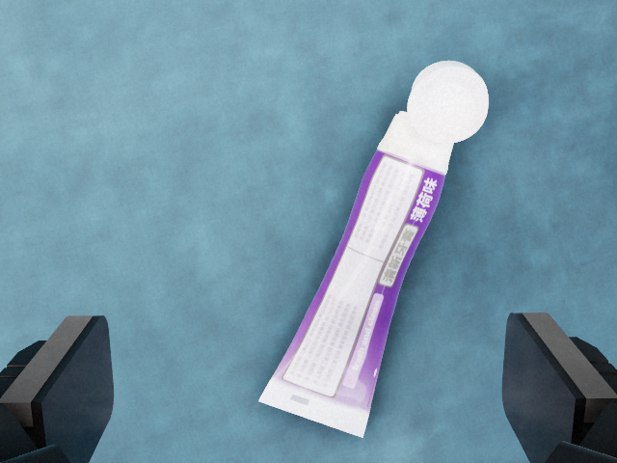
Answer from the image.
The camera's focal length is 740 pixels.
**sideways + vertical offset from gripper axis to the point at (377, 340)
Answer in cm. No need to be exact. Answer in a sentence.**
To line the gripper up with the point at (377, 340) in its own frame, it should move 3 cm to the right and 7 cm down.

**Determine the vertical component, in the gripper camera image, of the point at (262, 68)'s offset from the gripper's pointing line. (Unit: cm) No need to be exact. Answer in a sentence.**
The point at (262, 68) is 4 cm up.

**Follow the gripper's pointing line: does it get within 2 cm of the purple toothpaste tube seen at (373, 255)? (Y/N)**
N

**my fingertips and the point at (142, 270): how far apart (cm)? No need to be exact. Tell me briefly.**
21 cm in a straight line.

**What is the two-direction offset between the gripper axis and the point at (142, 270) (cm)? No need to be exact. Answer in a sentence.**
Aligning the claw with the point at (142, 270) in gripper coordinates takes 8 cm to the left and 5 cm down.

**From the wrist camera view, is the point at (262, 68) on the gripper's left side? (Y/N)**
Y

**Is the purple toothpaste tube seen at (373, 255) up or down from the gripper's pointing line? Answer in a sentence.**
For pointing at the purple toothpaste tube seen at (373, 255), the required vertical shift in the gripper frame is down.

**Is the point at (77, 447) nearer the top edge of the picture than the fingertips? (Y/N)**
N.

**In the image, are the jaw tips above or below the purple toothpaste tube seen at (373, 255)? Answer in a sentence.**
The jaw tips appear below the purple toothpaste tube seen at (373, 255) in the image.

